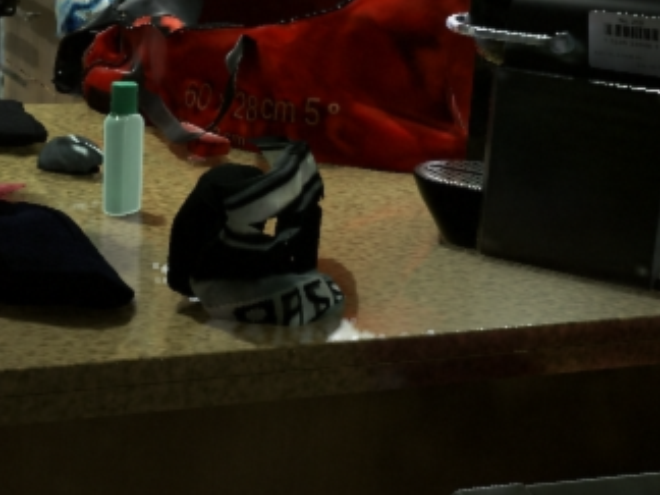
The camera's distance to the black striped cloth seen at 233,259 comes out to 1.4 m.
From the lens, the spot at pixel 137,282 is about 1.4 m away.
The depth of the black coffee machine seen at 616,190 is 1.5 m.
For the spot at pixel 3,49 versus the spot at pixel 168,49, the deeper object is the spot at pixel 3,49.
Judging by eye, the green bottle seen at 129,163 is 1.6 m from the camera.
